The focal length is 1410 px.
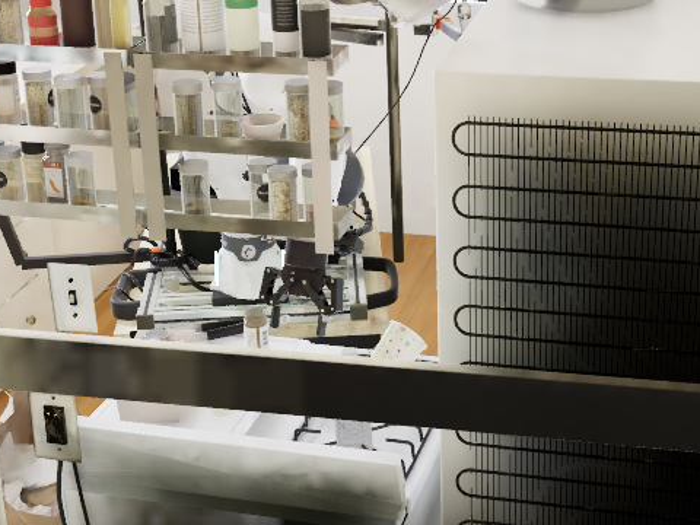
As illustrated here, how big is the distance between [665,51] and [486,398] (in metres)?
0.573

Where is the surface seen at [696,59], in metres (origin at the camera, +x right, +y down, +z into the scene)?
(0.494, -0.290, 2.003)

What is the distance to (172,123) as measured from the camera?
2.173 m

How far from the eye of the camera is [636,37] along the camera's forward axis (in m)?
2.122

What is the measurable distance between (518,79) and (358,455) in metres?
0.661

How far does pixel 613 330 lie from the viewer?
2083 mm

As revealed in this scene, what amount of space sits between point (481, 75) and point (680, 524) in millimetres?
775

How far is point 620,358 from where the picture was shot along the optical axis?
210.1 cm

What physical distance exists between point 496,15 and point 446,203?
38.3 cm

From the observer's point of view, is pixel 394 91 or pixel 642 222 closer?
pixel 642 222

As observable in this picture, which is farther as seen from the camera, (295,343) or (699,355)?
(295,343)

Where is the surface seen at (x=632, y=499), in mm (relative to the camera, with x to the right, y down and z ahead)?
(440, 370, 2194)

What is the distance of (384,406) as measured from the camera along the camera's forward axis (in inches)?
84.79

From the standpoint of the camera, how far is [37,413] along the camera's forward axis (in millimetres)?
2349

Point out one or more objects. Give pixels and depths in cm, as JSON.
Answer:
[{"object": "spice jar", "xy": [280, 204], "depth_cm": 208.8}, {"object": "herb jar", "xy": [188, 124], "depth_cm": 207.7}]

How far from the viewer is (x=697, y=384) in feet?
6.666

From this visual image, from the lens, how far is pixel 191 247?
3.304 meters

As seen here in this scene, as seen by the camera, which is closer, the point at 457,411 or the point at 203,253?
the point at 457,411
